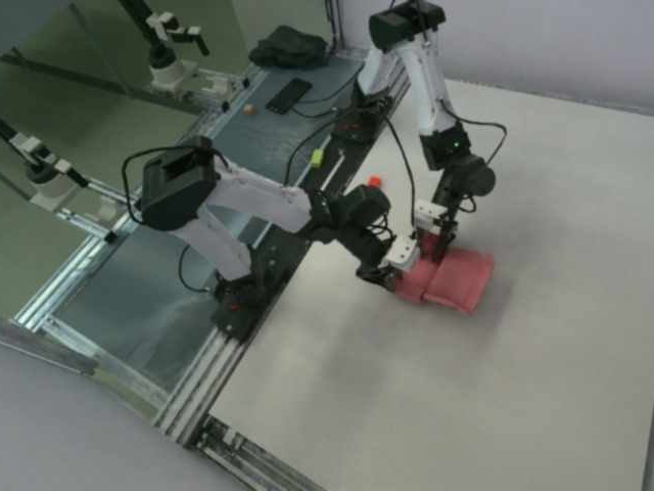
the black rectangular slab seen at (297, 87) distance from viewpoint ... 1.262 m
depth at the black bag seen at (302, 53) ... 1.271 m
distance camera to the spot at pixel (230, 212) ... 1.042 m
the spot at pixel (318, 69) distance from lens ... 1.316 m
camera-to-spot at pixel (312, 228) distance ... 0.670 m
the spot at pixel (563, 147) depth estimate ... 0.999 m
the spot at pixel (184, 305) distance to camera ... 0.913 m
